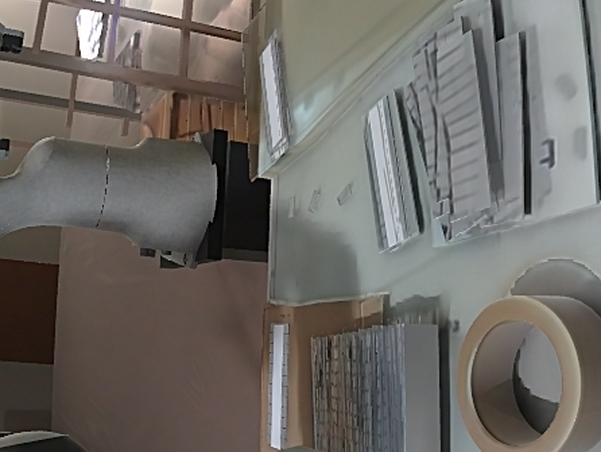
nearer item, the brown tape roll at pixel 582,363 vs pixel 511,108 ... The brown tape roll at pixel 582,363
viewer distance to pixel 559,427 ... 354 mm
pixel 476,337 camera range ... 420 mm
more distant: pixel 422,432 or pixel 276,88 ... Pixel 276,88
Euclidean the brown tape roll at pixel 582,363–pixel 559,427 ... 37 mm
